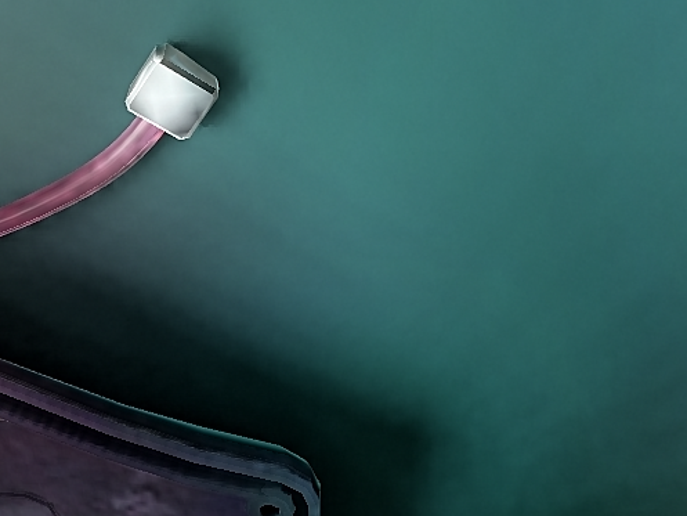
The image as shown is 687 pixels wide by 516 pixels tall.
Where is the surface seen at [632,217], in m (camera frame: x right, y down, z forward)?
(0.030, -0.004, 0.087)

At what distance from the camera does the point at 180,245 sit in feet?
0.31

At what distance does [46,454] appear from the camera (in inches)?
4.16

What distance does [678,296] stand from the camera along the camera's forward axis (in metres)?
0.09

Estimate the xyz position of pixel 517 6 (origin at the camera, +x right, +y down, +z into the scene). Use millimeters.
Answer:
(17, -24, 78)

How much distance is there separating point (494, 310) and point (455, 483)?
2.5cm

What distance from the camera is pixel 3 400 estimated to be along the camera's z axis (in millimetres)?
89

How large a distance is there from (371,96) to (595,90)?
0.02 metres

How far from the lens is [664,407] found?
0.10 meters

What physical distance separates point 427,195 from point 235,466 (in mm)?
36

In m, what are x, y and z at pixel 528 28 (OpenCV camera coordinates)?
(0.018, -0.022, 0.078)

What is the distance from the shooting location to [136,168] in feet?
0.29

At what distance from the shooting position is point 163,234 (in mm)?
93

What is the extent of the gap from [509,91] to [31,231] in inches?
2.18

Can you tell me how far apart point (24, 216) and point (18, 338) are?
0.069 ft

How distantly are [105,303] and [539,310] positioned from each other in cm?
5.0

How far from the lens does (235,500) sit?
0.348ft

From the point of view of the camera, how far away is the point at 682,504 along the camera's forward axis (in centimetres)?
10.4
